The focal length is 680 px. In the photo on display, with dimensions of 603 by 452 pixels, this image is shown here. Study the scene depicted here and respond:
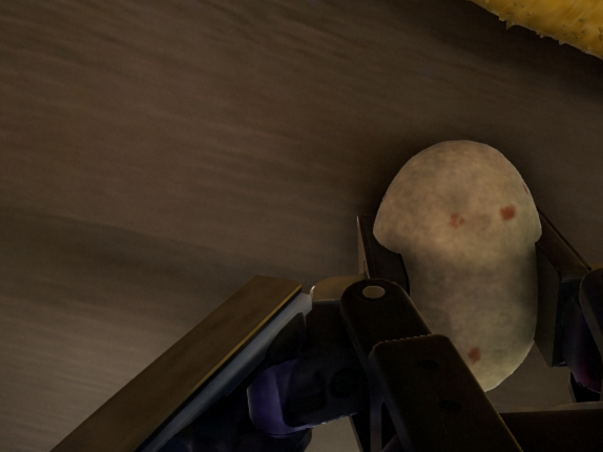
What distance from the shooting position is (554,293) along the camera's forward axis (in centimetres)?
13.2

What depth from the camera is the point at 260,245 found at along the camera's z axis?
0.173m

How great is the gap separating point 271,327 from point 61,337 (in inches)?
3.78

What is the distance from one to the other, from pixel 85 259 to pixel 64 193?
18mm

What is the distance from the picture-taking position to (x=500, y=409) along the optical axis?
0.096 meters

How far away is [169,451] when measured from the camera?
8.6 centimetres

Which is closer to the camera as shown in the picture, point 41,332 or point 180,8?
point 180,8

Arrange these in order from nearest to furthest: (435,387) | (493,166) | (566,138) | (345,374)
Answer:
(435,387) → (345,374) → (493,166) → (566,138)

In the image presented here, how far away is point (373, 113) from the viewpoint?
0.160 metres

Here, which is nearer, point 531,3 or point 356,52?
point 531,3

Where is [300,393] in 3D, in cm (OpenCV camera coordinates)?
(0.0, 2.9, 11.7)

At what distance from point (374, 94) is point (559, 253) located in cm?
5.5

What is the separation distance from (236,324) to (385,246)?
0.049 metres

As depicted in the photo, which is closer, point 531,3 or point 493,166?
point 531,3

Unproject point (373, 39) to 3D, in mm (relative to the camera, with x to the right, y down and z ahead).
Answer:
(16, -42, 153)

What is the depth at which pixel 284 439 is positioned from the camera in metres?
0.120

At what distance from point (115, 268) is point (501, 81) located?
105 mm

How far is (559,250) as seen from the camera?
0.138 meters

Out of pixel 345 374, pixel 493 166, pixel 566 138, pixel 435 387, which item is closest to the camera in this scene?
pixel 435 387

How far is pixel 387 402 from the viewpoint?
0.304 feet

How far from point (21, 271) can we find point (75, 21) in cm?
6.6

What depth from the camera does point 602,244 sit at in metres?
0.172

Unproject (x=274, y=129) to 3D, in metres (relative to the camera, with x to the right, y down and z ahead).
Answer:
(-0.006, -0.023, 0.161)
